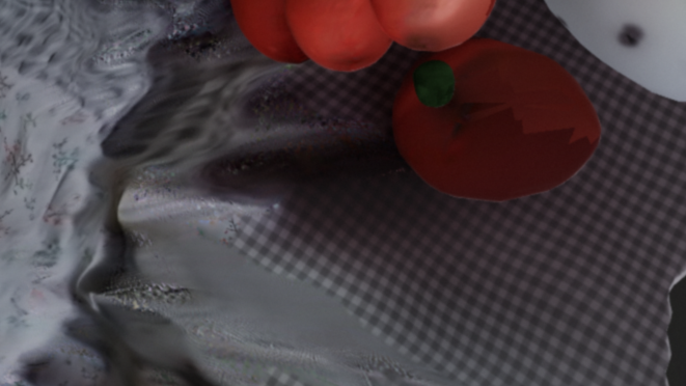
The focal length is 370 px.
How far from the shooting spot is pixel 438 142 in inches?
15.28

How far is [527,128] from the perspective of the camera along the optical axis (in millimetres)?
371

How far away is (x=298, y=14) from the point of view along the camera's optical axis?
1.174ft

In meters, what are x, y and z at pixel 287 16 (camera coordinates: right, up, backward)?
(-0.056, 0.181, -0.370)

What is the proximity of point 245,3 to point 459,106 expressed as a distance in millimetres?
268

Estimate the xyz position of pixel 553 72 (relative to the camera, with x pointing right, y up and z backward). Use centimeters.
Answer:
(21.9, 12.7, -39.0)

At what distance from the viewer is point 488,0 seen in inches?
13.10

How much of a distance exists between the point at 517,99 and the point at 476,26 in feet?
0.276

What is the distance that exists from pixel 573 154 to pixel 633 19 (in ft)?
0.537

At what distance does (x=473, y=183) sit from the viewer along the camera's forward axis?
0.398m

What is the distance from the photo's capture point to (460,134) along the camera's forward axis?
0.382 metres

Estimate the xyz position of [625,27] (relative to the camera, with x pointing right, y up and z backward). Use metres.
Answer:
(0.306, 0.181, -0.408)

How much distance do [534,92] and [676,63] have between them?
6.36 inches

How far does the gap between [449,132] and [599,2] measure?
231 mm

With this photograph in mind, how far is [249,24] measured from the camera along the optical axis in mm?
430

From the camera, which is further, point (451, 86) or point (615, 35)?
point (615, 35)

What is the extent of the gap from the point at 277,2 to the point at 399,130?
0.200 meters

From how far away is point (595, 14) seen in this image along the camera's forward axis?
429mm

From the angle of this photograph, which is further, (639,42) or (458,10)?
(639,42)

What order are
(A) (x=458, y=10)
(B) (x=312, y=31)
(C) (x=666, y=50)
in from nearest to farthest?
(A) (x=458, y=10)
(B) (x=312, y=31)
(C) (x=666, y=50)

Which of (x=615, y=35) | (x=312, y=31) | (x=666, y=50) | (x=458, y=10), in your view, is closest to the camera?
(x=458, y=10)

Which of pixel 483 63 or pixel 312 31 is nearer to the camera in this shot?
pixel 312 31

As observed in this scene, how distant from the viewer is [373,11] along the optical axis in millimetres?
351
